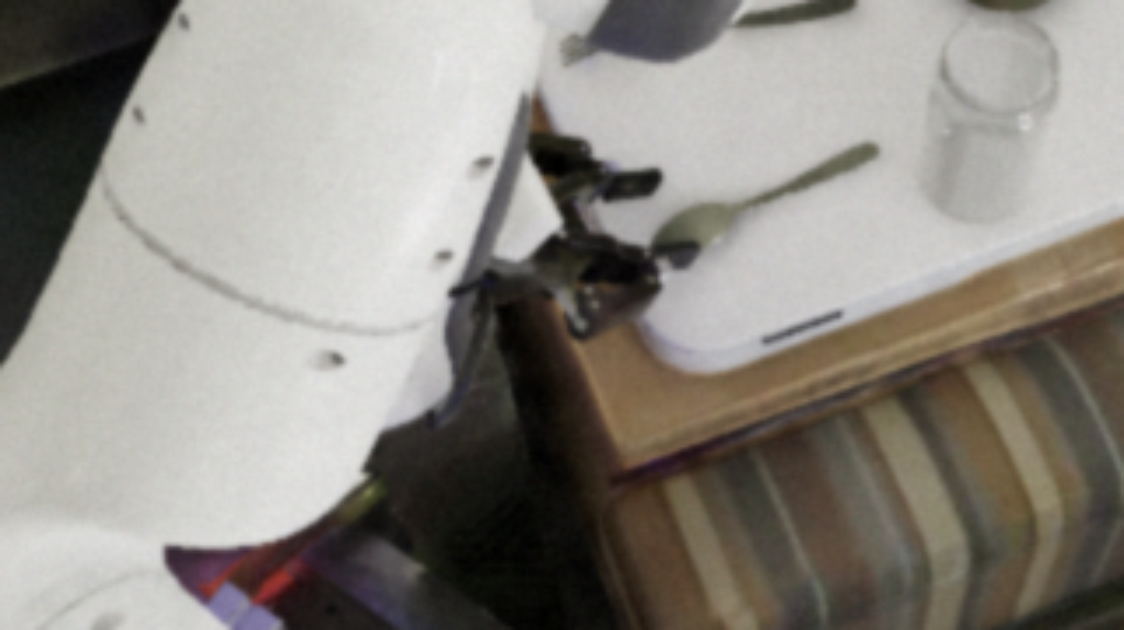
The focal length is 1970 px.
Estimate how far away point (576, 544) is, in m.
1.859
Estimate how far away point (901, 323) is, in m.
1.246
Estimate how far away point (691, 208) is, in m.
1.241
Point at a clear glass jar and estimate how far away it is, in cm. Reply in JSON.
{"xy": [975, 152], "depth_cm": 115.7}
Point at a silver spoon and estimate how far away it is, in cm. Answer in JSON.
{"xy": [698, 218], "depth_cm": 123.3}
